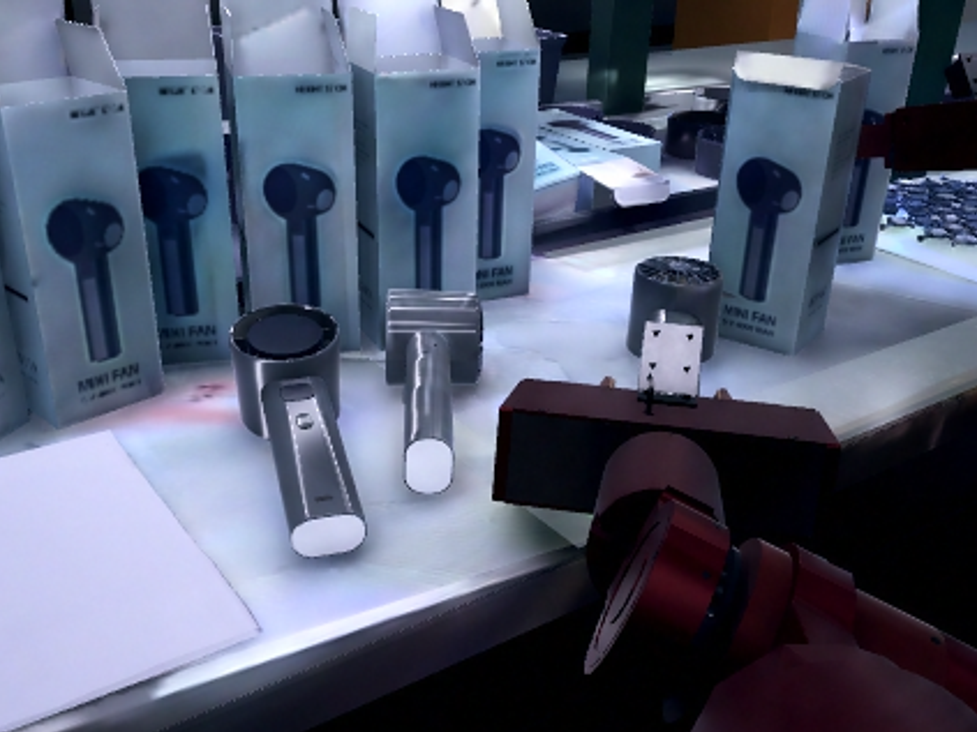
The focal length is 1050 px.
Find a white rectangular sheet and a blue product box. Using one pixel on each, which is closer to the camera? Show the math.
White rectangular sheet: pixel (42, 555), depth: about 47.9 cm
Blue product box: pixel (797, 206), depth: about 66.9 cm
Comparison: 47.9 < 66.9
Closer: white rectangular sheet
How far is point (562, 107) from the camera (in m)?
1.30
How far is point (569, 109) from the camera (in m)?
1.30
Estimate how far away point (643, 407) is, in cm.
47.2
